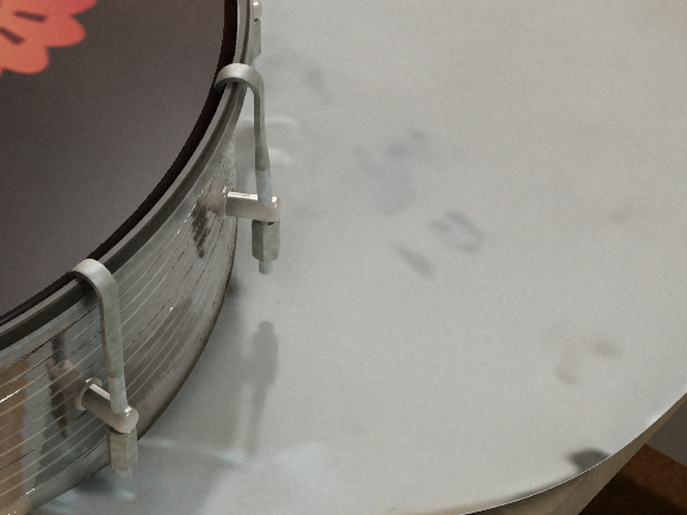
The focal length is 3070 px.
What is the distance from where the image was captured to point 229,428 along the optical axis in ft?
2.85

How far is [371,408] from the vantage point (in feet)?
2.87

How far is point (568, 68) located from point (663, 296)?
104 millimetres

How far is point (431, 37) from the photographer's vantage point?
0.99 metres

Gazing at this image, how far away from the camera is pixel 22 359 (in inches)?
31.31

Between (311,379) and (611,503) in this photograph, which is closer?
(311,379)

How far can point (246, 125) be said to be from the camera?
0.96 metres

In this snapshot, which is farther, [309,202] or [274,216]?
[309,202]

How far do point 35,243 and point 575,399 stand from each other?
171 mm

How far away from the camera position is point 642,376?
88.3 centimetres

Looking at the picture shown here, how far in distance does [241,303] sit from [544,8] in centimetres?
16.5

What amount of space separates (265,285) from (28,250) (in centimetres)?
12.5

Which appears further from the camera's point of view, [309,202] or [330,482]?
[309,202]

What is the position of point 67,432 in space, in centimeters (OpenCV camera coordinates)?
(-7.4, 4.7, 82.9)

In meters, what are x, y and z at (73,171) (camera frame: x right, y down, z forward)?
(-0.072, -0.023, 0.819)

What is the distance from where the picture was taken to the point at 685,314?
90.0 cm

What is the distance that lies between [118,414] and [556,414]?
133 millimetres

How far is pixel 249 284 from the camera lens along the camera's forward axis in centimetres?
90.9

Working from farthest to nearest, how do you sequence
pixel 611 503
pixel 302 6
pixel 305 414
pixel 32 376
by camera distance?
pixel 611 503 → pixel 302 6 → pixel 305 414 → pixel 32 376

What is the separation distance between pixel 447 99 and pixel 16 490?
21.7 cm

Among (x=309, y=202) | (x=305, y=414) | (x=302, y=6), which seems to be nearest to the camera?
(x=305, y=414)

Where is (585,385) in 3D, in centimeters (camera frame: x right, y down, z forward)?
(6.9, 3.7, 88.2)

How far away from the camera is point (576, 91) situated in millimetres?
972
